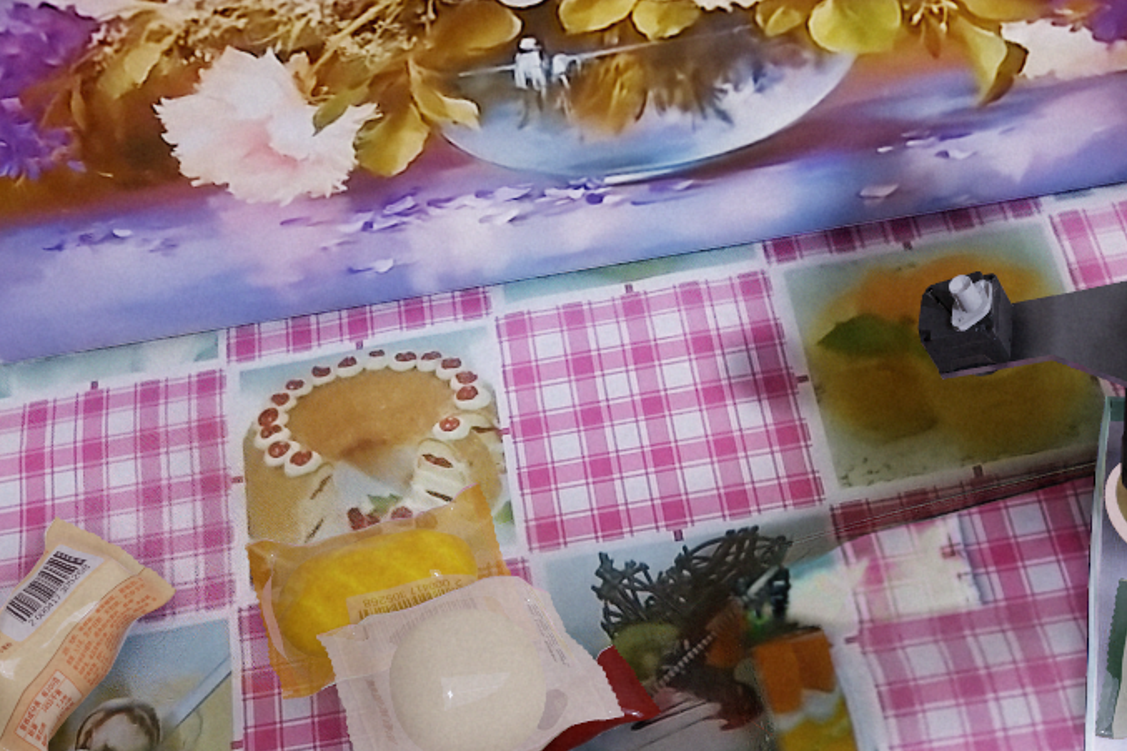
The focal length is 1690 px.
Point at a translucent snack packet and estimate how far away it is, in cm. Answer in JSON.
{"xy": [436, 676], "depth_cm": 61.2}
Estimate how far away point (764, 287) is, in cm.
76.0
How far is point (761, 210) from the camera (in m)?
0.756
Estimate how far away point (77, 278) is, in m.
0.765
